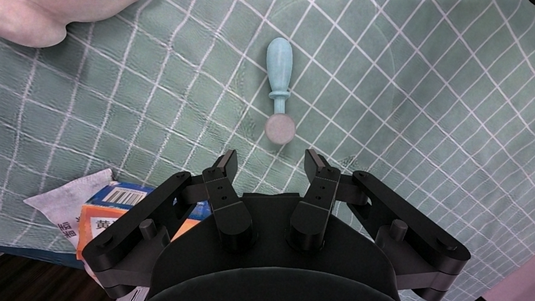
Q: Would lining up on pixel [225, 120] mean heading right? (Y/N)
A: N.
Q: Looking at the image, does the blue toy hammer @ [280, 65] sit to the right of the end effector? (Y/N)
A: Y.
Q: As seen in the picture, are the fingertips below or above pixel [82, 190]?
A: Above.
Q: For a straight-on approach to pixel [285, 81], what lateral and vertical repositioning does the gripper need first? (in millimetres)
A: 17 to the right and 69 up
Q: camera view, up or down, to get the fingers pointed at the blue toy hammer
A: up
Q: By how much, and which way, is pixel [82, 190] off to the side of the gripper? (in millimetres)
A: 270 to the left
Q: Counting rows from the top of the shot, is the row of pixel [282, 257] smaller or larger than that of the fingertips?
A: Larger.
